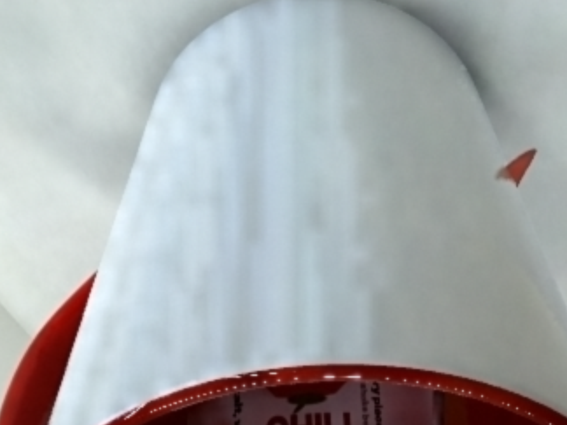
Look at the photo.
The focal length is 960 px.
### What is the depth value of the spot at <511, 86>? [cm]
21.5cm

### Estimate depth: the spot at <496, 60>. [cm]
21.1cm

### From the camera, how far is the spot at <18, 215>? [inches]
9.2in

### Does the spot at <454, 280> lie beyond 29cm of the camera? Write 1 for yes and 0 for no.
0

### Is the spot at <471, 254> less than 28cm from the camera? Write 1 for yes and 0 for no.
1

